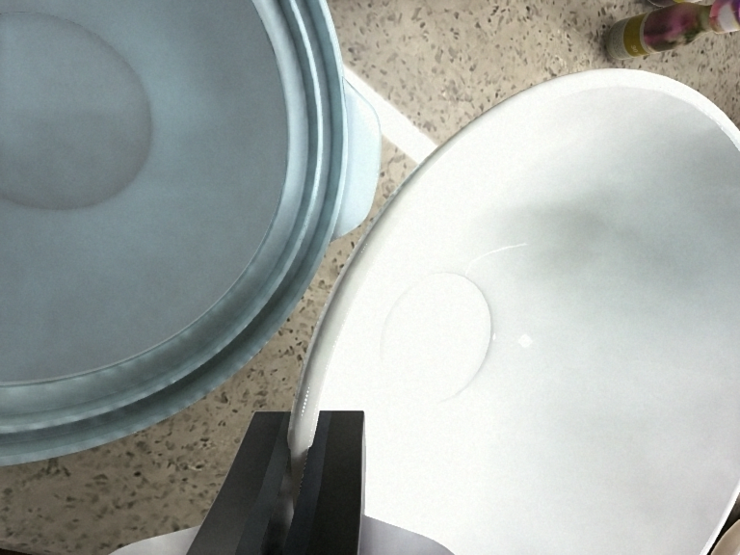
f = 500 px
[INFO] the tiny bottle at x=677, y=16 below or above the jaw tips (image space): above
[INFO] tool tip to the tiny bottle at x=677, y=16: 12.1 inches
